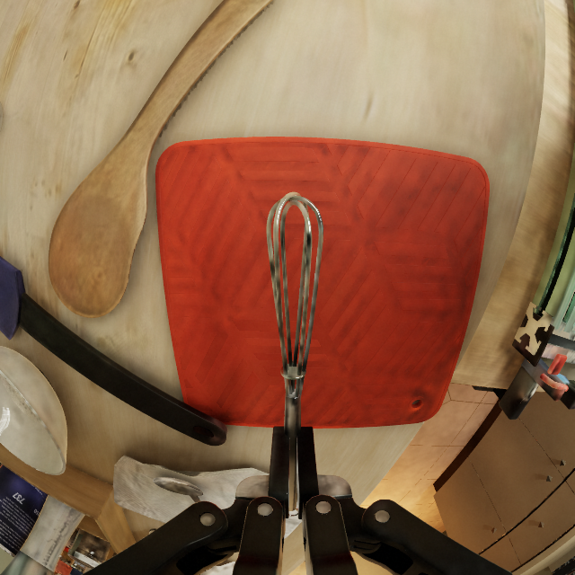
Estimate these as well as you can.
- What is the separation between the fingertips and the wooden spoon located at (97, 229)?
- The gap between the jaw tips and the wooden spoon located at (97, 229) is about 157 millimetres.
- Tell me how much farther the gripper must advance to line up with the metal spoon located at (181, 486).
- Measured along the approach axis, the fingertips are short of the metal spoon located at (181, 486) by 63 millimetres.
- If the gripper were to line up with the metal spoon located at (181, 486), would it shift left or right?
- The metal spoon located at (181, 486) is positioned to the gripper's left.
- From the wrist camera's point of view, how high or low is the metal spoon located at (181, 486) relative to the gripper's aim?
- In the gripper's frame, the metal spoon located at (181, 486) sits relative to its pointing line, up or down, at 153 millimetres down.
